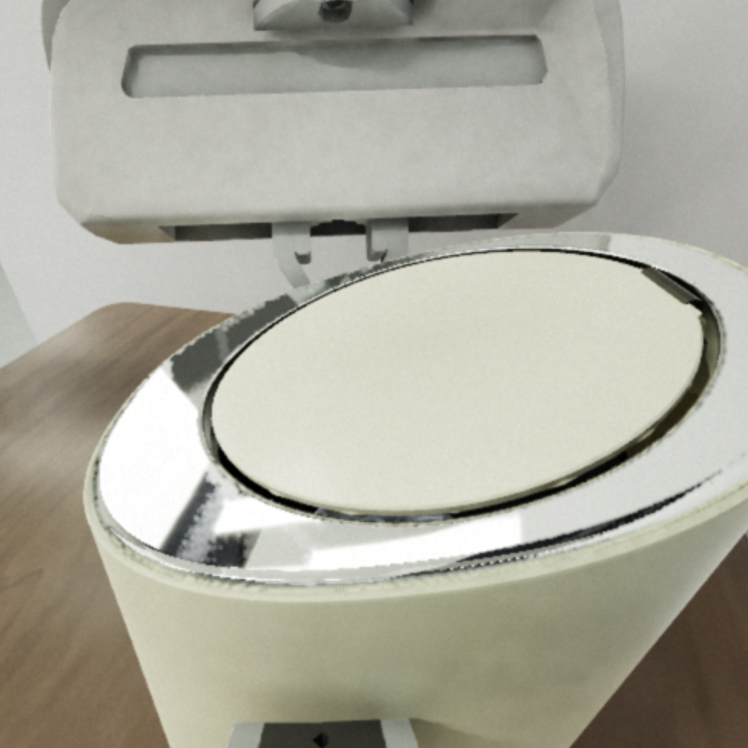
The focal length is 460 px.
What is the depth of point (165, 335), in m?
0.481
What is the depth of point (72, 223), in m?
0.519
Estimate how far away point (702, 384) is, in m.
0.091
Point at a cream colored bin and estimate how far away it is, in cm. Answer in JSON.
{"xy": [473, 668], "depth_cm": 6.8}
